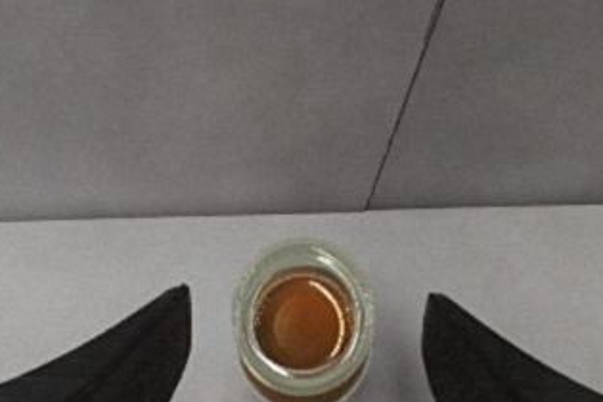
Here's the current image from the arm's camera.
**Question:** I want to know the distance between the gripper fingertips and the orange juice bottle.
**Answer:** 15mm

